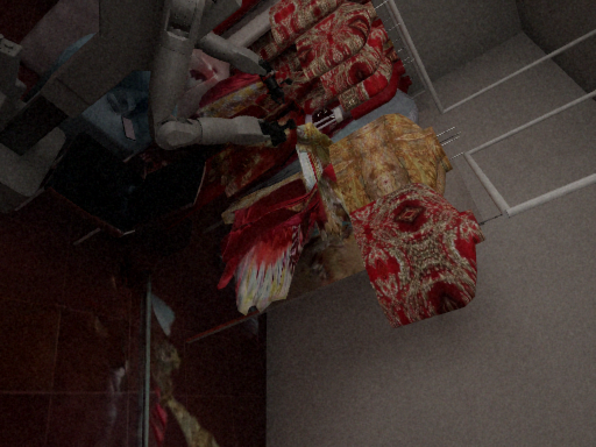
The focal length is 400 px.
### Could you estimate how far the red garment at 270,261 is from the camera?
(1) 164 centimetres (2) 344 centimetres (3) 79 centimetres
1

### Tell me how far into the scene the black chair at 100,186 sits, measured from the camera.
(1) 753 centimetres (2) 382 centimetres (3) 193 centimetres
3

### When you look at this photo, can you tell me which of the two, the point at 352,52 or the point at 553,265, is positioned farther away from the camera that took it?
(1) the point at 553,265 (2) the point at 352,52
1

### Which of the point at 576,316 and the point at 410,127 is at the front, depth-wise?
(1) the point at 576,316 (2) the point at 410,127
2

